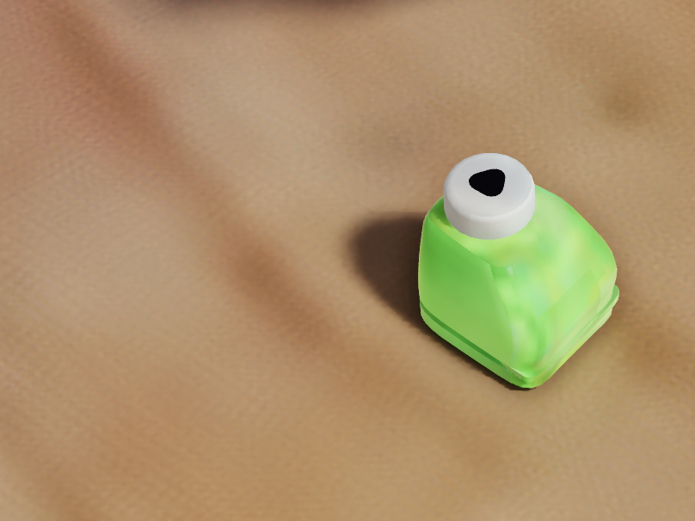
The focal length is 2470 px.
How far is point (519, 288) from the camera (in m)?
0.42
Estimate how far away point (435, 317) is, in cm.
43.8
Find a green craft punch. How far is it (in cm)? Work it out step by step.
Pixel: (518, 274)
Edge pixels: (430, 207), (586, 340)
Span in pixels = √((586 - 430)² + (340 - 207)²) = 205 px
Real span ≈ 3.7 cm
Distance from the camera = focal length · real span / span in pixels = 2470 · 3.7 / 205 = 44.6 cm
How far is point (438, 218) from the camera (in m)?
0.42
